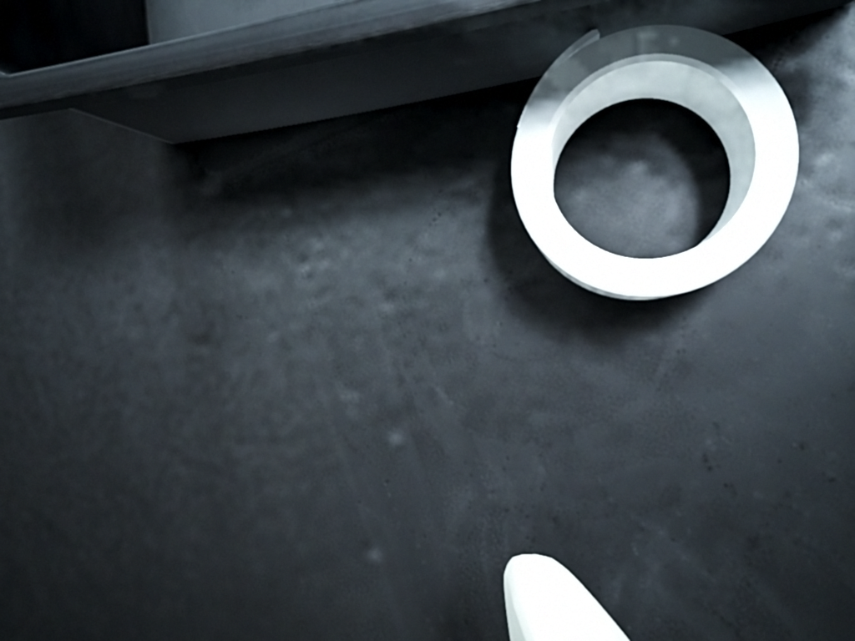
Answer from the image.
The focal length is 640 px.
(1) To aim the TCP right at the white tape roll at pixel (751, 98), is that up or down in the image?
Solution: Up
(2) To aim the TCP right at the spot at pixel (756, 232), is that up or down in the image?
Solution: Up
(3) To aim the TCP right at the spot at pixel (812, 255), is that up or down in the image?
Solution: Up
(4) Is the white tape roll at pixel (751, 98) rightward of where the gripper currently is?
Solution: Yes
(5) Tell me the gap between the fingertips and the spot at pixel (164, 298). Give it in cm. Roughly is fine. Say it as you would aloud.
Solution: Ten centimetres
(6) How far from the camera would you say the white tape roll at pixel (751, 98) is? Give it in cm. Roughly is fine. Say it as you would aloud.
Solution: Eleven centimetres
